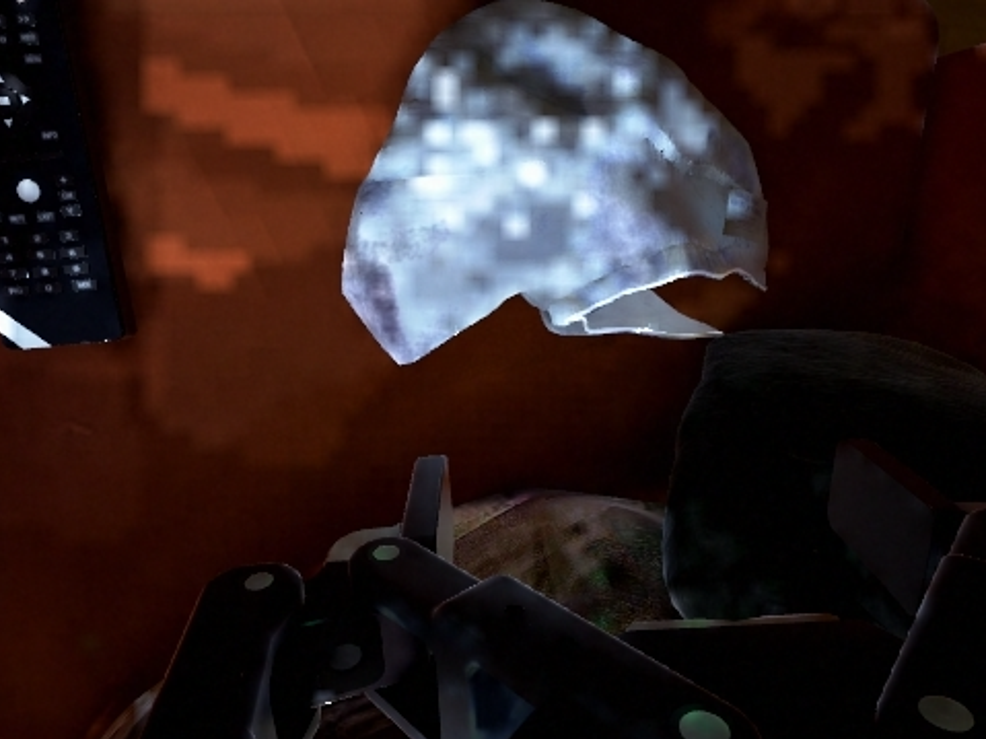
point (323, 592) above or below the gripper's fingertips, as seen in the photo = below
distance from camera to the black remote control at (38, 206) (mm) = 322
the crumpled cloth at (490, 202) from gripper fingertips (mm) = 159
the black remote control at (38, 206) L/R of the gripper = left
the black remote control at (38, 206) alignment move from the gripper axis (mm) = 235 left / 48 up
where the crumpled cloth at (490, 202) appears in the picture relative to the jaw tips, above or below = above
